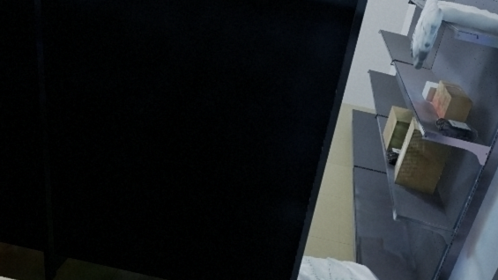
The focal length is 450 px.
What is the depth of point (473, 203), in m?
2.07
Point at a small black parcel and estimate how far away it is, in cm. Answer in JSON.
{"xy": [450, 130], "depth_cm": 198.2}
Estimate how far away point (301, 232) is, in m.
1.94
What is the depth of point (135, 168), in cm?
195.0
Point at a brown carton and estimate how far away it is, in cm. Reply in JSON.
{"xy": [456, 110], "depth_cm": 213.2}
